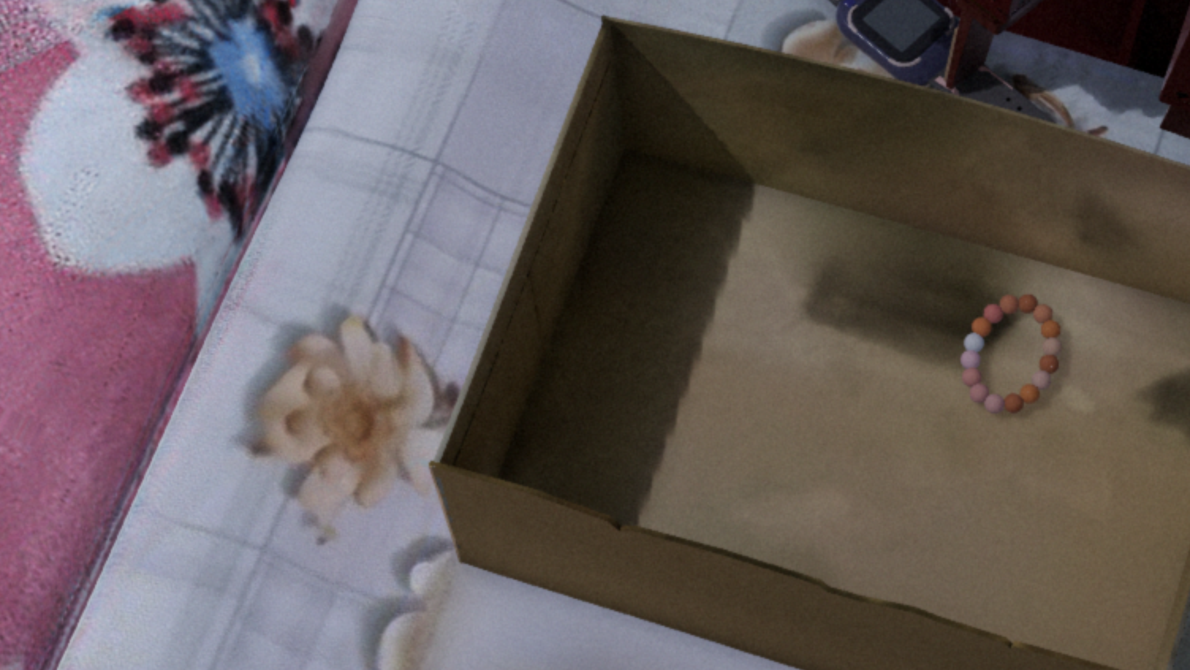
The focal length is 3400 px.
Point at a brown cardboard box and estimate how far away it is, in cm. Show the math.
Pixel: (733, 335)
Endpoints: (772, 660), (952, 93)
Size in the image = √((952 − 772)² + (660 − 93)²) = 595 px
Real size ≈ 25.8 cm
Distance = focal length × real size / size in the image = 3400 × 25.8 / 595 = 147.4 cm
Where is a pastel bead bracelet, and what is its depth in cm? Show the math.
Pixel: (970, 376)
Endpoints: (962, 354), (1060, 354)
Size in the image = 1060 − 962 = 98 px
Real size ≈ 4.4 cm
Distance = focal length × real size / size in the image = 3400 × 4.4 / 98 = 152.7 cm
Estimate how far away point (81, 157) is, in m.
1.591
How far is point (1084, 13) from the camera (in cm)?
186.7
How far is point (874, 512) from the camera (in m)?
1.520
